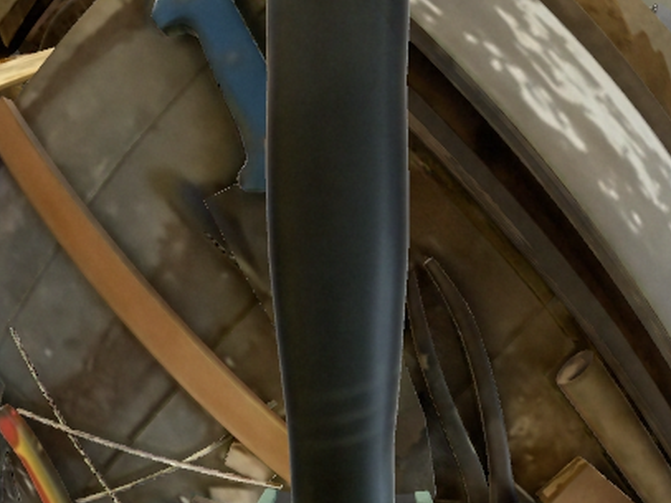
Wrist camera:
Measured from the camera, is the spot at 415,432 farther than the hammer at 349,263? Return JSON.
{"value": true}
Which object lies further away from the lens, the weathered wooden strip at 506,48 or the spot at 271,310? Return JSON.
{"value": "spot at 271,310"}
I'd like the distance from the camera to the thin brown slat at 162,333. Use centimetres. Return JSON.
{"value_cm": 19.0}
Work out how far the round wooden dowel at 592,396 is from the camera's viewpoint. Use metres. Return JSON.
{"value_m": 0.170}
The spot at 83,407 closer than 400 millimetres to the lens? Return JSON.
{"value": true}
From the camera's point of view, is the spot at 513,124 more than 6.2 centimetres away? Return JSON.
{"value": true}
